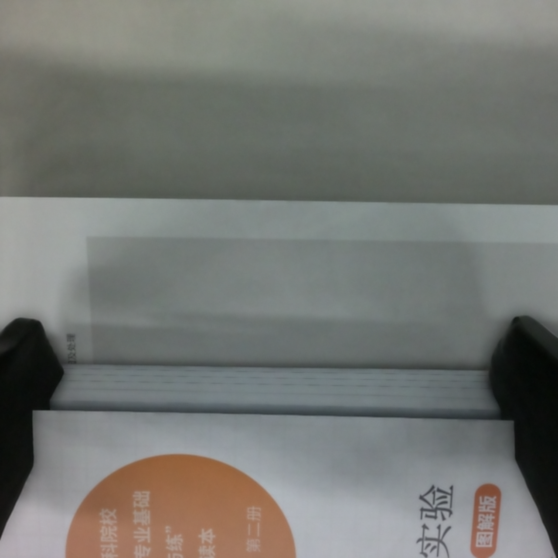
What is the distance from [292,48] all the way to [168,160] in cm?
5.9

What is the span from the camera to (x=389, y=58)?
6.11 inches

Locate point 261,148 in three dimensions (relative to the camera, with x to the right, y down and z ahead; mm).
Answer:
(-6, -48, 160)

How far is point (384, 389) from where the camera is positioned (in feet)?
0.339

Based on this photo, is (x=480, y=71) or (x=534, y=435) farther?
(x=480, y=71)

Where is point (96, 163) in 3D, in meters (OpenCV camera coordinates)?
(-0.067, -0.042, 0.160)

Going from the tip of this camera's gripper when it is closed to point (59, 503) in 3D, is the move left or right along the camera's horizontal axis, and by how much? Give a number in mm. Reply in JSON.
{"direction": "left", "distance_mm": 47}

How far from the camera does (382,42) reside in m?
0.154

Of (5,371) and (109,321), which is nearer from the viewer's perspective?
(5,371)

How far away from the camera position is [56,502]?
0.095m

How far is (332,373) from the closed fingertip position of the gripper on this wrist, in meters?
0.017

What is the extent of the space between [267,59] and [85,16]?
0.065 meters

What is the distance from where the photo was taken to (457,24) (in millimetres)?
154

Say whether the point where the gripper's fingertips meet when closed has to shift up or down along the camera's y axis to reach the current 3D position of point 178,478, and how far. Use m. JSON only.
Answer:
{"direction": "down", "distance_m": 0.027}

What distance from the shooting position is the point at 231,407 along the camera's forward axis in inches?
3.91

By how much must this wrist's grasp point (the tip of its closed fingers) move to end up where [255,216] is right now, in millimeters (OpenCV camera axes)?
(-5, -31, 3)

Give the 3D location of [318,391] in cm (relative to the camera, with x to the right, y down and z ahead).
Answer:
(0.9, 2.6, 10.3)

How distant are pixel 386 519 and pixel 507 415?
35 millimetres

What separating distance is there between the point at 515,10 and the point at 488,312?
0.116 m

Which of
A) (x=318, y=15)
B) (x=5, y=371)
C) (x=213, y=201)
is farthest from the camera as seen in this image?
(x=318, y=15)

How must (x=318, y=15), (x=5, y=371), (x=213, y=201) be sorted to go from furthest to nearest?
(x=318, y=15) → (x=213, y=201) → (x=5, y=371)

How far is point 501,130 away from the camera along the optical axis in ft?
0.522

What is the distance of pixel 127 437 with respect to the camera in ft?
0.306

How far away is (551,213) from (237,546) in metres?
0.106

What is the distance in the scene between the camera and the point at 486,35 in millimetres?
154

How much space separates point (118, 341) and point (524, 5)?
17.3 centimetres
